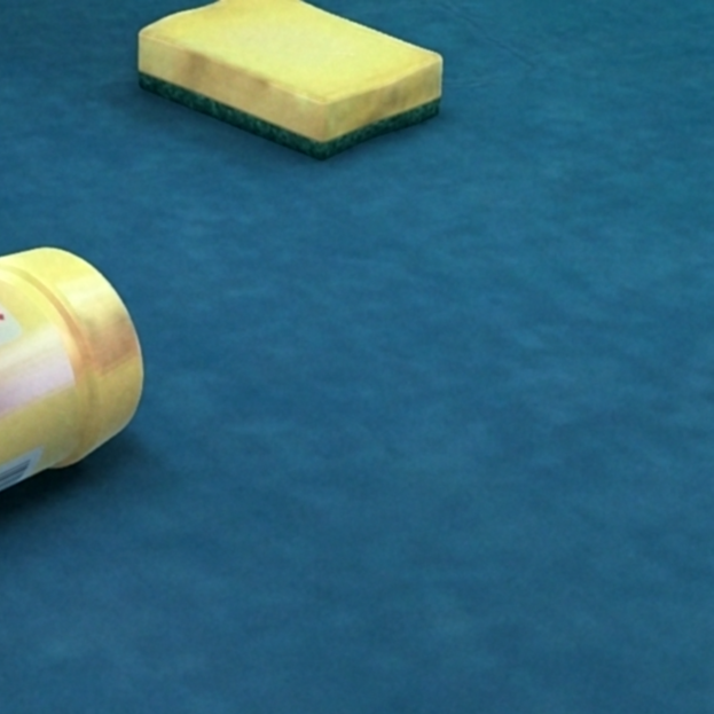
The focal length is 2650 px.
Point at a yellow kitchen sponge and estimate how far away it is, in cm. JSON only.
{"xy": [301, 89], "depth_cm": 92.8}
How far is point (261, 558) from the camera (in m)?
0.709
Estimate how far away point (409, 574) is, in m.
0.703
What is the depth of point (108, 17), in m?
1.049
